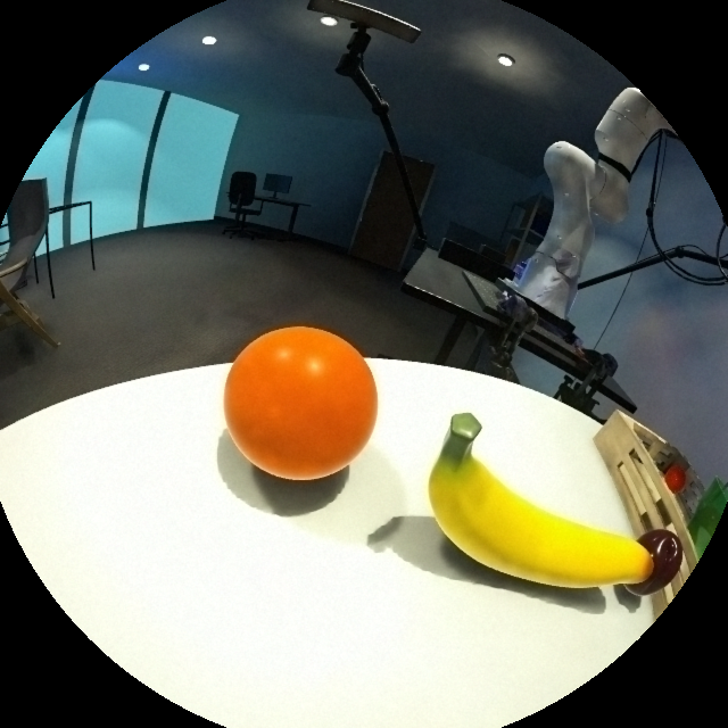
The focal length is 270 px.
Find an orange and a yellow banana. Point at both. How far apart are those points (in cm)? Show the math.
Orange: pixel (272, 387), depth ≈ 8.8 cm
Yellow banana: pixel (460, 504), depth ≈ 8.5 cm
Gap across the image ≈ 8.0 cm
Depth gap = 8.8 − 8.5 = 0.3 cm
Total distance = √(gap across the image² + depth gap²) = √(8.0² + 0.3²) = 8.0 cm
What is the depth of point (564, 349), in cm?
41.1
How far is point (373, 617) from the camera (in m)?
0.075
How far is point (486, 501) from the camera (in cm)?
8.7
